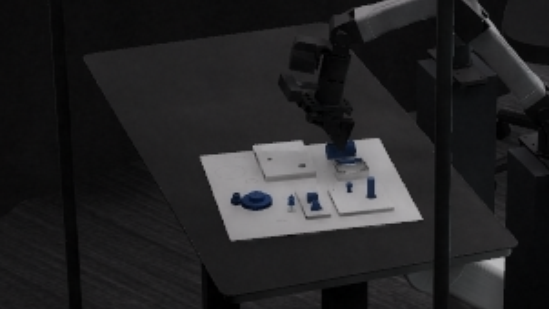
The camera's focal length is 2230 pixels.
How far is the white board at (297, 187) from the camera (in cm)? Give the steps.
True size: about 38.2 cm
Edges: (214, 197), (399, 177)
Size in pixels = sqrt((399 - 214)^2 + (197 - 177)^2) = 186 px
Distance from the camera = focal length * true size / size in pixels = 2230 * 38.2 / 186 = 458.0 cm
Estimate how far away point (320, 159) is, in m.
4.63
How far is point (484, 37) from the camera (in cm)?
450.2
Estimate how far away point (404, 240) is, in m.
4.32
